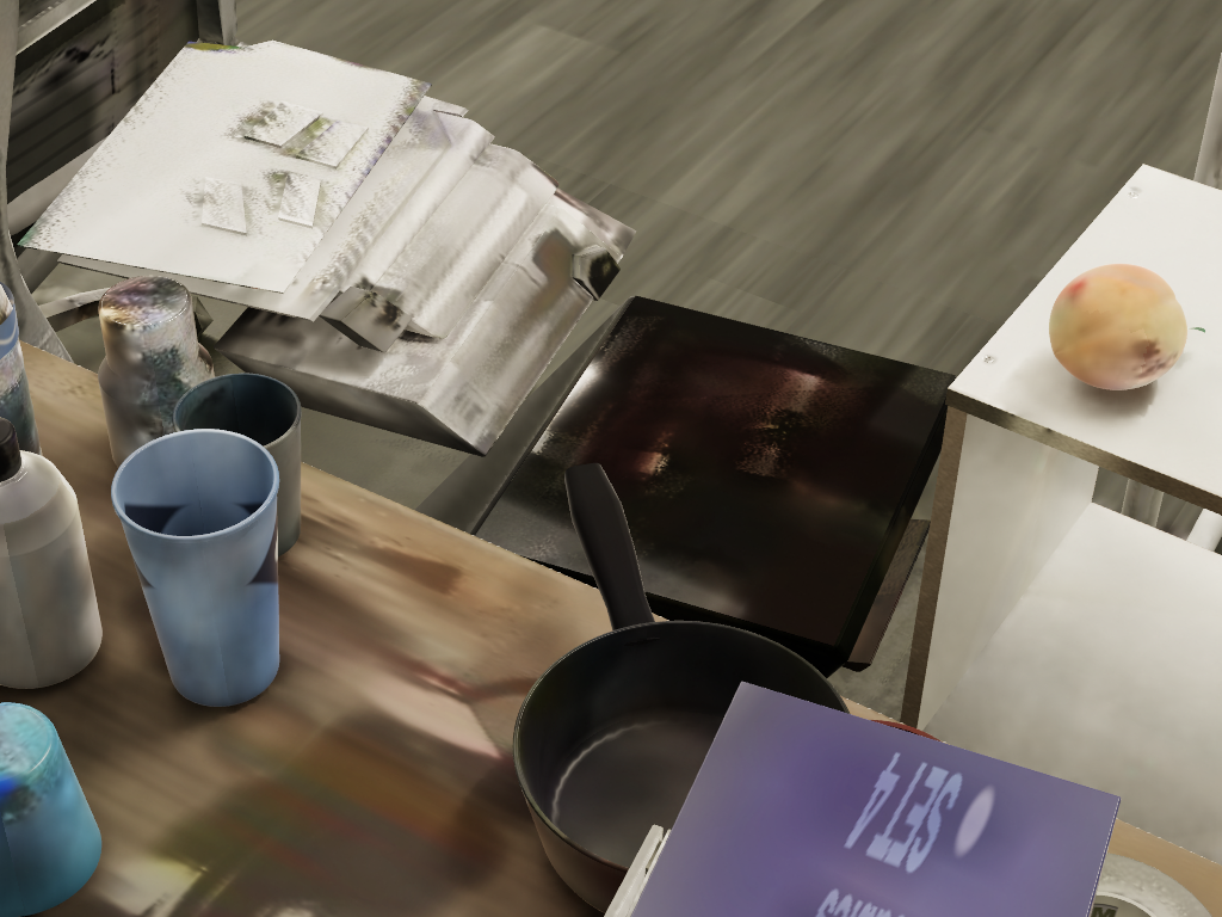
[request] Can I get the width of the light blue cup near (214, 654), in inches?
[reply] roughly 2.9 inches
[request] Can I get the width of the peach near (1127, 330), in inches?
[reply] roughly 2.9 inches
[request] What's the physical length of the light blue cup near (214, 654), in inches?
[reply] roughly 5.9 inches
